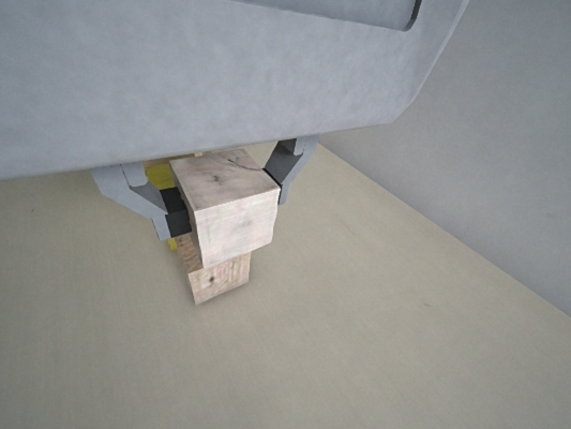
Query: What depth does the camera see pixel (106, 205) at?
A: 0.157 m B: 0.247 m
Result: B: 0.247 m
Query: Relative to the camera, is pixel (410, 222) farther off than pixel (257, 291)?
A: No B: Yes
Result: B: Yes
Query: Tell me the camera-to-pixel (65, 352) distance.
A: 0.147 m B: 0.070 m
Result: A: 0.147 m
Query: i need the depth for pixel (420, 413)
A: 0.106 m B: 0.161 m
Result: B: 0.161 m
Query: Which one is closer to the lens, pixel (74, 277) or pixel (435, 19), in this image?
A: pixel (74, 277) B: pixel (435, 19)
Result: B: pixel (435, 19)
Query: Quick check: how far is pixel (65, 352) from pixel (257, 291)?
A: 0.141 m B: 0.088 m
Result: A: 0.141 m
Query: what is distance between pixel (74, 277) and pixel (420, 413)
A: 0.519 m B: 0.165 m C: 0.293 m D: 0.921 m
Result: C: 0.293 m
